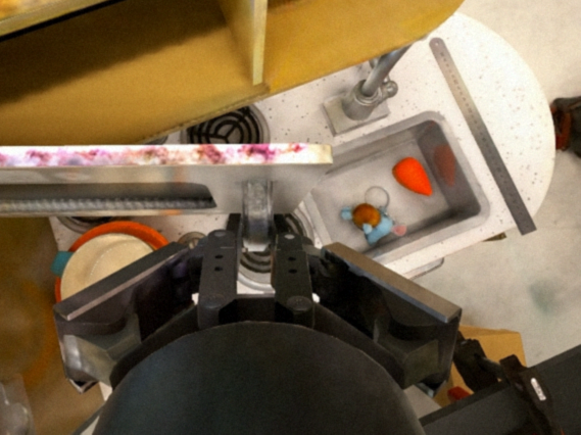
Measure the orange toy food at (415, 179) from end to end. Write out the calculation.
Real span ≈ 7.3 cm
Opposite edges: (398, 162), (430, 194)
Span in the image = √((430 − 398)² + (194 − 162)²) = 45 px
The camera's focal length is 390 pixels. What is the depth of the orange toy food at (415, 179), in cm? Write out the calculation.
Distance = focal length × real span / span in the image = 390 × 7.3 / 45 = 63.3 cm
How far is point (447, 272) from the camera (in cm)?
111.9
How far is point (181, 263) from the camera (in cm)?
15.9
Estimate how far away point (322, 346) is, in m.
0.077
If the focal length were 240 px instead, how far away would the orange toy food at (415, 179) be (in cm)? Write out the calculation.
Distance = focal length × real span / span in the image = 240 × 7.3 / 45 = 38.9 cm
